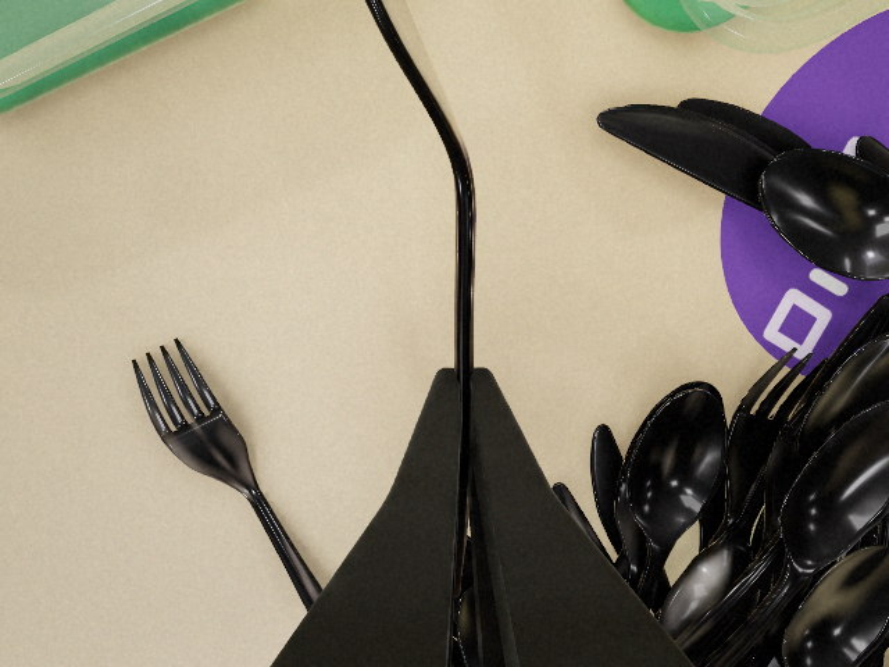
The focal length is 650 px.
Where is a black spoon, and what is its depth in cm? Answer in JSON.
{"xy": [811, 218], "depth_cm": 18.8}
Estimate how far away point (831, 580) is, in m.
0.195
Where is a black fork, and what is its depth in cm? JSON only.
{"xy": [204, 445], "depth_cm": 21.8}
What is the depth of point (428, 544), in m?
0.066
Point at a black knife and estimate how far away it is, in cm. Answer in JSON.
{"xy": [679, 134], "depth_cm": 18.3}
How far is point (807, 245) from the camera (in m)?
0.188
